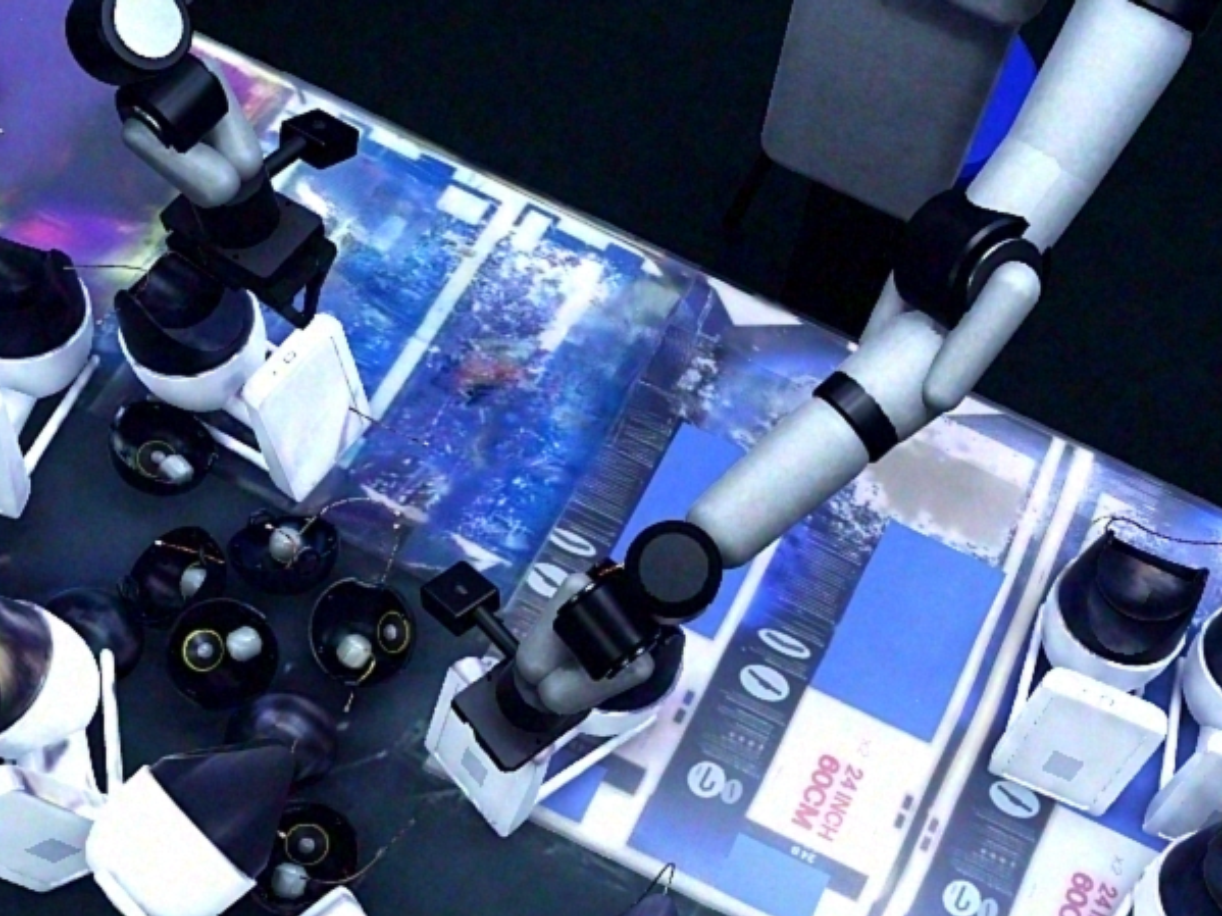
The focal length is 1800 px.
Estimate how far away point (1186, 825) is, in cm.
147.2
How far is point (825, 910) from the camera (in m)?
1.44
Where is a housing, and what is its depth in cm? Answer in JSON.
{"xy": [15, 684], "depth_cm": 129.3}
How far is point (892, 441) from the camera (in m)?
1.19
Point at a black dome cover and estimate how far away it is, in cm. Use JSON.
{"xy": [384, 621], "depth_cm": 147.2}
